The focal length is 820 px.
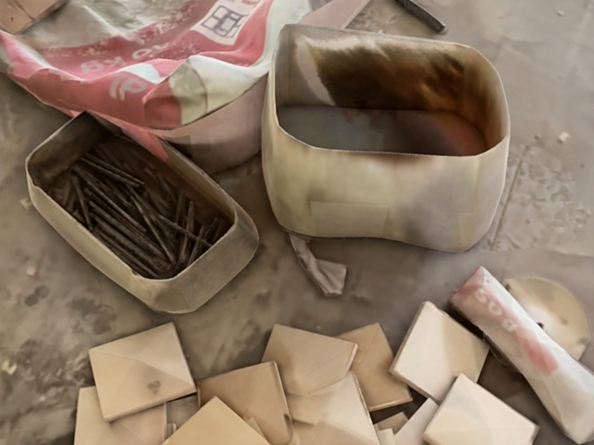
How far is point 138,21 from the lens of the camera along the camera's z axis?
0.80 meters

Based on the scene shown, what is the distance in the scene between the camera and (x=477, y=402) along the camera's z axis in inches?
24.08

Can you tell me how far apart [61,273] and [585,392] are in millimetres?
427

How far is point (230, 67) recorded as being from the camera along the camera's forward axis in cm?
62.6

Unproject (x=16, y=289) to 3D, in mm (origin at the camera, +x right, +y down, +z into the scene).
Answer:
(-229, 54, 670)

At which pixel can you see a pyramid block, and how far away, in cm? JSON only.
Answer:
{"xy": [142, 356], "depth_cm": 62.0}

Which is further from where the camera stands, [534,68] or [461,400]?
[534,68]

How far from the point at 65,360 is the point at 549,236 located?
416 millimetres

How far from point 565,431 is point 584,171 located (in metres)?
0.24

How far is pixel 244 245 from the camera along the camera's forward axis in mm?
651

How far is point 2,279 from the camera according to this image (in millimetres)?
673

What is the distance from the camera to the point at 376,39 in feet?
2.02

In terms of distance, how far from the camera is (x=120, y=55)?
777 millimetres

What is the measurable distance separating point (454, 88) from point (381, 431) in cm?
27.9

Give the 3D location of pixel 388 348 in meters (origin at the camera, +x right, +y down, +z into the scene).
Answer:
(0.070, 0.097, 0.635)

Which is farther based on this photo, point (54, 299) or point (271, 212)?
point (271, 212)

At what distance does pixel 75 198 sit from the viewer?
69.0 centimetres

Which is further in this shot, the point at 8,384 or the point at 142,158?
the point at 142,158
